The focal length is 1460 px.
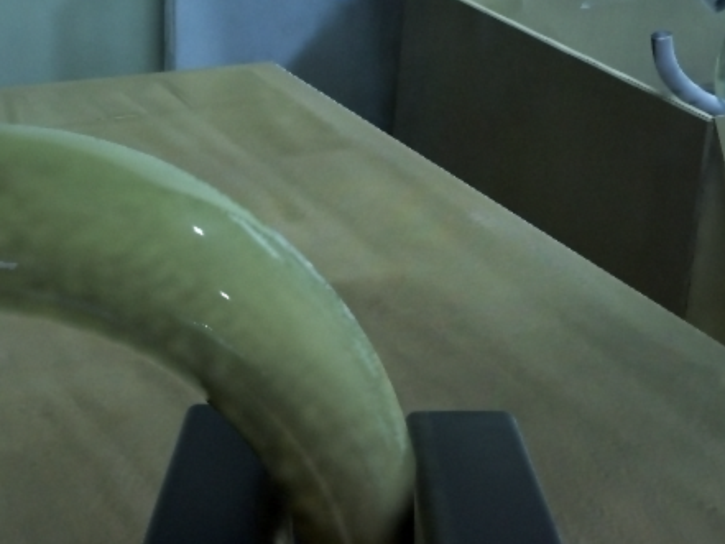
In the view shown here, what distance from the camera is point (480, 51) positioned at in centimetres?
163.7

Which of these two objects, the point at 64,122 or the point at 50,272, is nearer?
the point at 50,272

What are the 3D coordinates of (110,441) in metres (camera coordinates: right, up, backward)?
(-0.068, -0.046, -0.396)

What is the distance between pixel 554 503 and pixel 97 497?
118 millimetres

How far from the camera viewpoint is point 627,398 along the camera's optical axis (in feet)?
1.422

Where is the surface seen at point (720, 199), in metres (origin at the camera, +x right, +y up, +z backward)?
(0.330, 0.067, -1.349)

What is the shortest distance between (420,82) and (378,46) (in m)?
0.134

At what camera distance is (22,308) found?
6.9 centimetres

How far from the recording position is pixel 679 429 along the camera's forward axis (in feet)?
1.371

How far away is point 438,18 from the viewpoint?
67.63 inches

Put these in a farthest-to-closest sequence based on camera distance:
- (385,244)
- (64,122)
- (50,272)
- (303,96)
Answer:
(303,96) > (64,122) > (385,244) > (50,272)

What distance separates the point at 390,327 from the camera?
1.538 feet

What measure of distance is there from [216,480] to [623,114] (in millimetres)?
1362

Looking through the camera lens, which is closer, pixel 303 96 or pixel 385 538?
pixel 385 538

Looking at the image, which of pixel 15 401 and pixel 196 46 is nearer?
pixel 15 401

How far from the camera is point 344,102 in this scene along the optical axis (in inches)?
74.70

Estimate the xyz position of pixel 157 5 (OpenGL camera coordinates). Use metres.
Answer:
(-0.250, 0.324, -1.765)

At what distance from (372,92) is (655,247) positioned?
0.623 metres

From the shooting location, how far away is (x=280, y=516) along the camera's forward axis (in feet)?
0.245

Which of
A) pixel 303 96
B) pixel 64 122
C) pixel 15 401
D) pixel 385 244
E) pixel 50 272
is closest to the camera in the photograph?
pixel 50 272

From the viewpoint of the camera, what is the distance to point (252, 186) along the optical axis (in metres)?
0.579

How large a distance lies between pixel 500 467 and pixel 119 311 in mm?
25

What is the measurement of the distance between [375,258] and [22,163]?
448 millimetres
